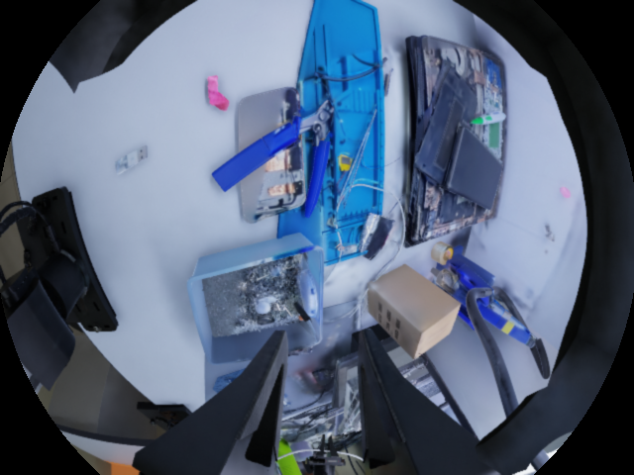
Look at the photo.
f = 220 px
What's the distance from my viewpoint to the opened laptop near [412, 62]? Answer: The camera is 21.3 cm from the opened laptop near [412, 62].
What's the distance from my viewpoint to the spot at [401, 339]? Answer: The camera is 29.9 cm from the spot at [401, 339].
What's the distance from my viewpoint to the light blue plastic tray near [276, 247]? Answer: The camera is 23.2 cm from the light blue plastic tray near [276, 247].
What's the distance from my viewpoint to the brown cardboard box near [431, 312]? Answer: The camera is 27.0 cm from the brown cardboard box near [431, 312].
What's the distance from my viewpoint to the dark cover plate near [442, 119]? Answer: The camera is 22.6 cm from the dark cover plate near [442, 119].
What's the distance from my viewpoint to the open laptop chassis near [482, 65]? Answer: The camera is 21.7 cm from the open laptop chassis near [482, 65].
